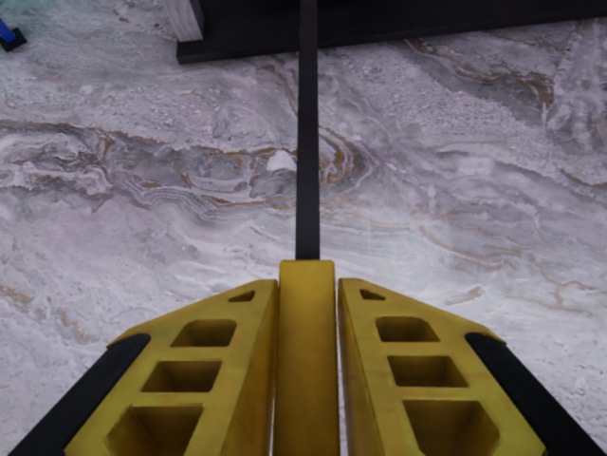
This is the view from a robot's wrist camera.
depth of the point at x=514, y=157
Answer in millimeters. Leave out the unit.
260

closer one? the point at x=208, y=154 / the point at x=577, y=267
point at x=577, y=267

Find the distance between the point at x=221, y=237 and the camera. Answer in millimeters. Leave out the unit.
250

